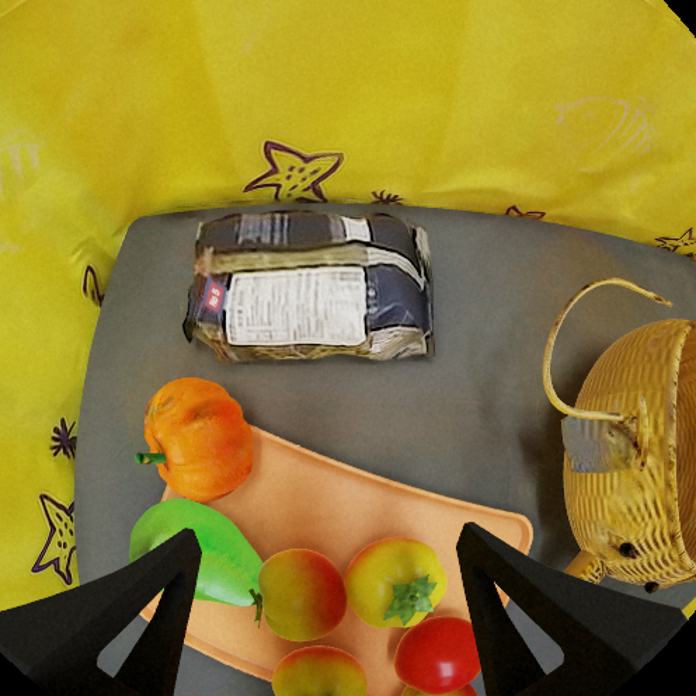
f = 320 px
- Give me the in-plane correction for aiming the gripper at the dark food bag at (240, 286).
- 6.5 centimetres to the left and 6.7 centimetres up in the gripper's own frame.
- From the camera, how far is the orange pumpkin?
- 16.2 centimetres.
- gap between jaw tips and the spot at (230, 448)?
- That's about 9.9 centimetres.
- what's the forward distance to the dark food bag from the fingertips along the approach axis
- Around 16.0 centimetres to go.
- How far does the arm still need to advance before the fingertips are even with the wicker basket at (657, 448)?
- I'd say 2.3 centimetres.
- In this picture, the orange pumpkin is left of the gripper or right?
- That's left.
